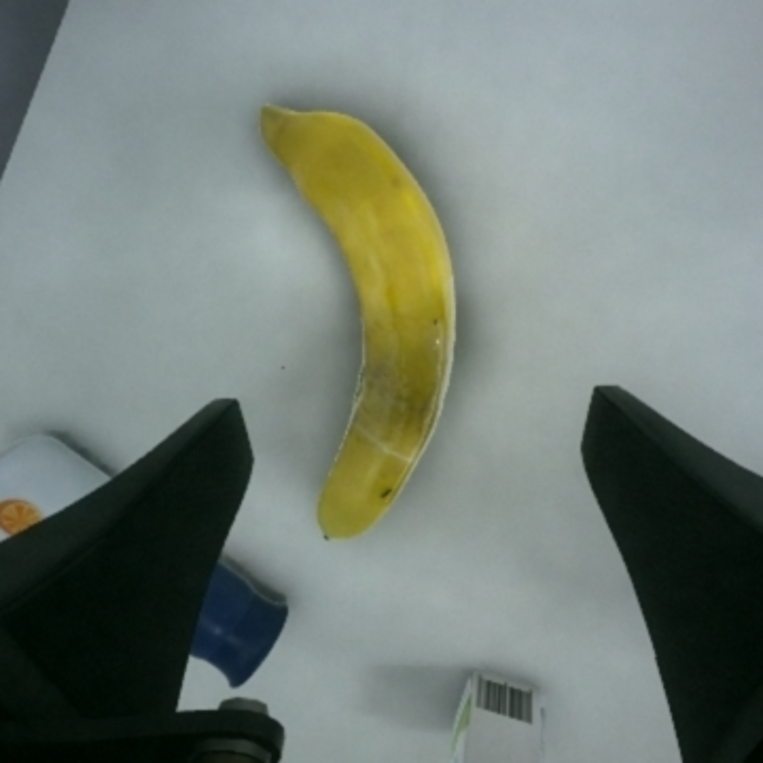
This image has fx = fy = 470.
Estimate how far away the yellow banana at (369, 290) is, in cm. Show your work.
True size ≈ 13.6 cm
Opposite edges: (343, 114), (399, 493)
Size in the image = √((399 − 343)² + (493 − 114)²) = 383 px
Distance from the camera = focal length × true size ÷ size in the image = 470 × 13.6 ÷ 383 = 16.7 cm
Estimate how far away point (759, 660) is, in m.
0.062
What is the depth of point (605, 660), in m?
0.261
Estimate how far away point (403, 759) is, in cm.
36.9
